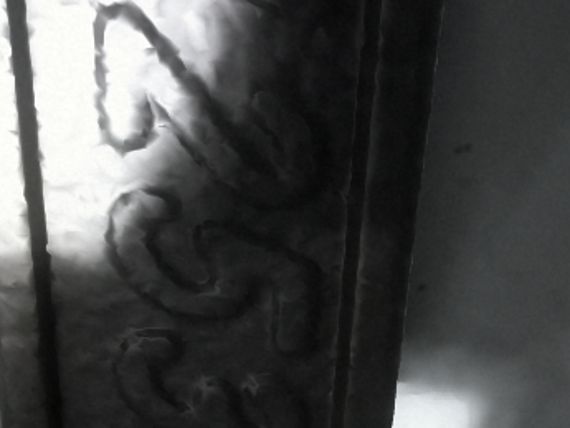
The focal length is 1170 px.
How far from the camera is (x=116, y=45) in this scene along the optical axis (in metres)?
0.12

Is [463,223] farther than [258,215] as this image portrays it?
Yes

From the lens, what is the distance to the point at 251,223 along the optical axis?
0.13 metres

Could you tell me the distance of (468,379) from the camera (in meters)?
0.18

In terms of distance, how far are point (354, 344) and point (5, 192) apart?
0.04 metres

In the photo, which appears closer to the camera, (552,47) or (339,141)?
(339,141)

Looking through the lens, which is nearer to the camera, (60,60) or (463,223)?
(60,60)

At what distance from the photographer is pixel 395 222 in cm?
13.0

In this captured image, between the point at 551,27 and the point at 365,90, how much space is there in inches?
1.55

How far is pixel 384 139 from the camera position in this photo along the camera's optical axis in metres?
0.12

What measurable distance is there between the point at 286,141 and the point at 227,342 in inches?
1.12

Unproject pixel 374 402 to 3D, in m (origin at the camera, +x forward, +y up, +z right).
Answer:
(0.144, -0.023, 0.011)

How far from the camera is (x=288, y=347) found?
0.14m

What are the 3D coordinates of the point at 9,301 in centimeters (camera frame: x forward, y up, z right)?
(13.4, -1.0, -3.2)

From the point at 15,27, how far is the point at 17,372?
4.5 centimetres

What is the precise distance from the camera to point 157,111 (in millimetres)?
123

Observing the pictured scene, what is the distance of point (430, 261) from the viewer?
0.555 feet
